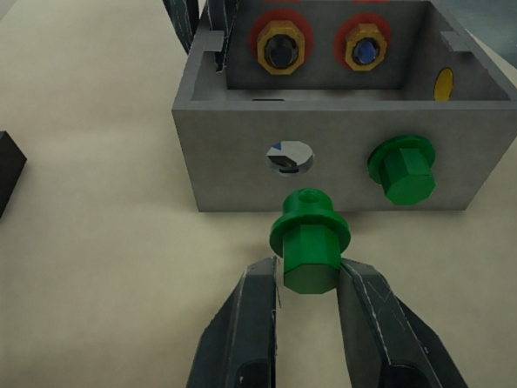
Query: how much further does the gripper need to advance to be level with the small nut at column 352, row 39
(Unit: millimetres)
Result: 117 mm.
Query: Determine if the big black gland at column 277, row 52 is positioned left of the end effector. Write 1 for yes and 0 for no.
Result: 1
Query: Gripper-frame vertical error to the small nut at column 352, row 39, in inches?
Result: Up: 2.7 in.
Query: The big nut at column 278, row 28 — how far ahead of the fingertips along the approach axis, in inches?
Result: 4.5 in.
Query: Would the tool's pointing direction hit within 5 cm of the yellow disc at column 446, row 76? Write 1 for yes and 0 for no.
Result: 0
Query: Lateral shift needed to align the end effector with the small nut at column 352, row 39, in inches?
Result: Right: 1.3 in.
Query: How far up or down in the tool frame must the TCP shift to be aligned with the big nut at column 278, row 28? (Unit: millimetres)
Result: Up: 74 mm.
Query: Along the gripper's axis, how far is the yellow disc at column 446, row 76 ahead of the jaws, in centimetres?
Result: 8.5 cm.
